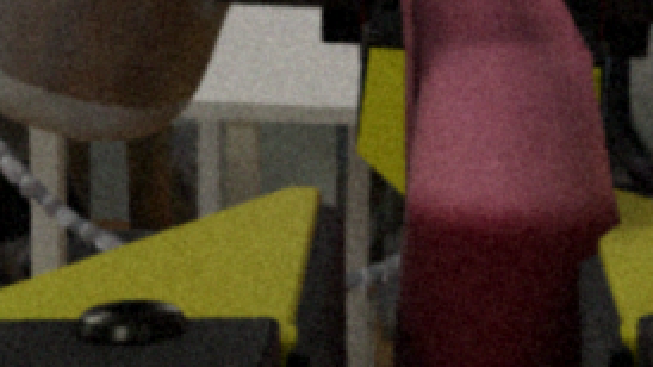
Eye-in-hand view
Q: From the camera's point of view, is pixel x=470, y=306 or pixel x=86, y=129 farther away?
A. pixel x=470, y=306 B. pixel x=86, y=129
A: B
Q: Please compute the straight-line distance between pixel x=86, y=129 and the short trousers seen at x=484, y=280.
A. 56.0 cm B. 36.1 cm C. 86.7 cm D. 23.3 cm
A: A
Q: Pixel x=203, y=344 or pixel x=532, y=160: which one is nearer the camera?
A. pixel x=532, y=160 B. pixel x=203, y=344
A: B
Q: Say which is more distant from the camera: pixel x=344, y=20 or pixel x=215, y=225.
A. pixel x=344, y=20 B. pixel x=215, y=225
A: A
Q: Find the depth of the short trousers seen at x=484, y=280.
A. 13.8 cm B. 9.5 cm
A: B
